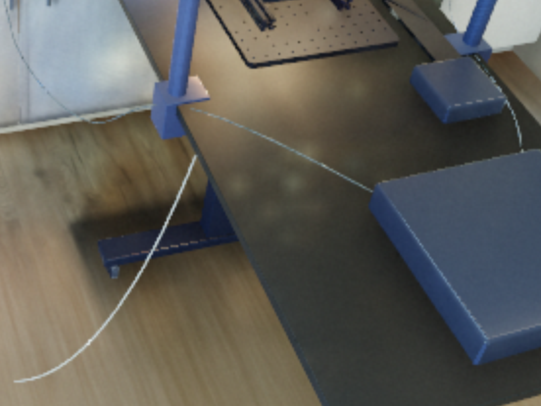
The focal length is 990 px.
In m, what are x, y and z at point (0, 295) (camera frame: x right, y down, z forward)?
(-0.636, 0.219, 2.293)

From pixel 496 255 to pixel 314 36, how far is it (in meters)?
0.571

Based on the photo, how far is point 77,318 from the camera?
7.506ft

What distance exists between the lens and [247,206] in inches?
58.70

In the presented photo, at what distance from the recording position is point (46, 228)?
2455 millimetres

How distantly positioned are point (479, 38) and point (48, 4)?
39.85 inches

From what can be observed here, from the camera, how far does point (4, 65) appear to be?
2388mm

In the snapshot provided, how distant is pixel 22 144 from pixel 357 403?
161.8 cm

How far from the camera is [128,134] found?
8.991 feet

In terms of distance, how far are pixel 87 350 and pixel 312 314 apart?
39.35 inches

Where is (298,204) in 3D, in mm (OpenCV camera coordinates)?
(42, 2, 1512)

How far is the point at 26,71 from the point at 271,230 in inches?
47.34

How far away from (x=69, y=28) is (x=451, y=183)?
4.019ft

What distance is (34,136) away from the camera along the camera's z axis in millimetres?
2671

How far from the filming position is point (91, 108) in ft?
8.586

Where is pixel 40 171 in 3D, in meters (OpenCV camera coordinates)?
(-0.614, -0.082, 2.584)

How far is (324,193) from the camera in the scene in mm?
1539

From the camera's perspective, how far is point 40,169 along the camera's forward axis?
2.589 meters
